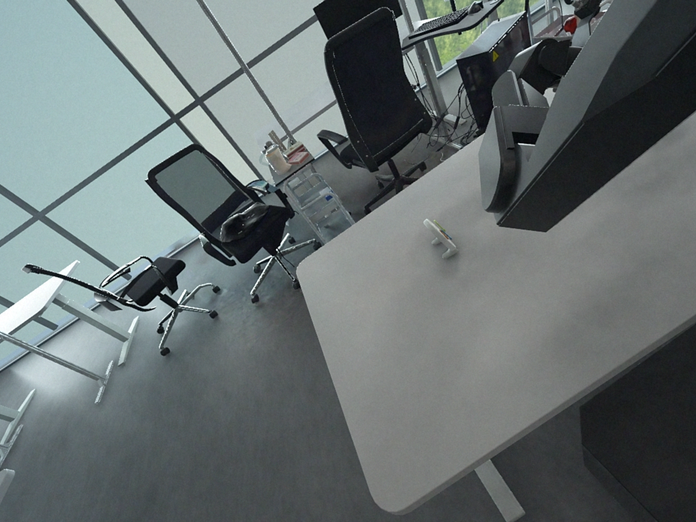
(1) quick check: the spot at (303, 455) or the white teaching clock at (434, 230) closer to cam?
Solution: The white teaching clock at (434, 230).
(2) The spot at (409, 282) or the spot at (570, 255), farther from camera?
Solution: The spot at (409, 282).
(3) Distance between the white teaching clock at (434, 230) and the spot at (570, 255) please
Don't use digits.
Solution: Two hundred fifty-one millimetres.
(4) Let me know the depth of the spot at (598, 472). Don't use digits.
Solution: Seven hundred ninety-nine millimetres.
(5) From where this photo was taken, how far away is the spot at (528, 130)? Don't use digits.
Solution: Four hundred eight millimetres.
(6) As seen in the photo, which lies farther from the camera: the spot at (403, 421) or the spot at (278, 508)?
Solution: The spot at (278, 508).
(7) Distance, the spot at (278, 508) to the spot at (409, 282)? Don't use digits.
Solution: One thousand one hundred eighty-one millimetres.
